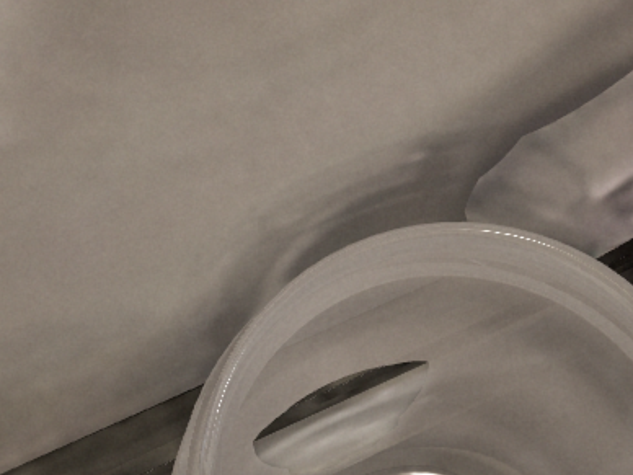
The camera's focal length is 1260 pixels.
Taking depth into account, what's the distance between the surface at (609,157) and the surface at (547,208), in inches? 0.5 in
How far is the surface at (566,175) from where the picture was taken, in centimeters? 19.6 cm
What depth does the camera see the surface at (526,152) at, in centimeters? 19.7 cm
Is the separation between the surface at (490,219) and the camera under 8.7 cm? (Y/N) N
